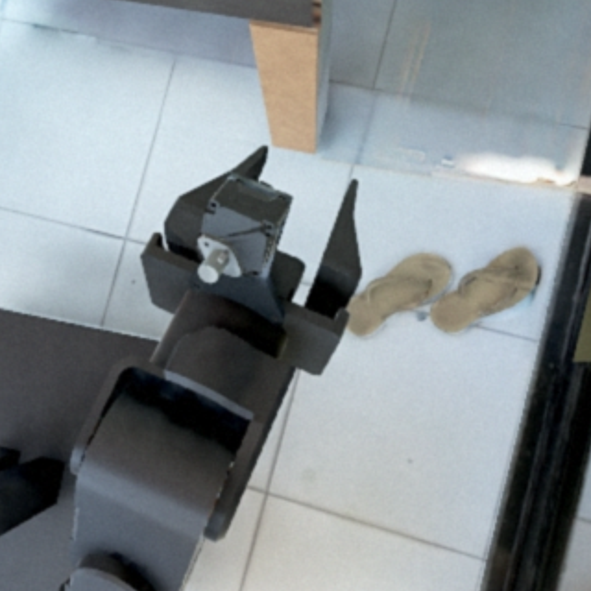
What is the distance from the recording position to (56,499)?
107.9 centimetres

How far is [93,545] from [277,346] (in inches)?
4.99

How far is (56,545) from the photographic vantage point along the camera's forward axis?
1077mm

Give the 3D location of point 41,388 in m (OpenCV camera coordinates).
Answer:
(-0.496, 0.183, 1.108)

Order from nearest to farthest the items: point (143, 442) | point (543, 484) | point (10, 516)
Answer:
point (143, 442) < point (10, 516) < point (543, 484)

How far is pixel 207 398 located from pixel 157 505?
0.157ft

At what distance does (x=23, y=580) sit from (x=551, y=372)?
114.7 centimetres

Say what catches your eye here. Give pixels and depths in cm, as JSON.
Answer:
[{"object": "beige flip flop", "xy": [381, 303], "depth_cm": 135.1}]

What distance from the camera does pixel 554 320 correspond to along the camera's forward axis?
1340 mm

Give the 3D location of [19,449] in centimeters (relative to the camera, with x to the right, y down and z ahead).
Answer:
(-53.7, 30.1, 109.7)

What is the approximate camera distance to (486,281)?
4.429ft

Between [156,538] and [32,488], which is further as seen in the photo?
[32,488]

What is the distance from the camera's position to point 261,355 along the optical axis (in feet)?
0.86

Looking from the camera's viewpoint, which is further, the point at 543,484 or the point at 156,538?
the point at 543,484

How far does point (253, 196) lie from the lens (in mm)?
212

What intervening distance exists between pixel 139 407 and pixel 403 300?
1140 mm

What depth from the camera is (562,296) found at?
1345mm

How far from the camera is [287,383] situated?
0.859 ft
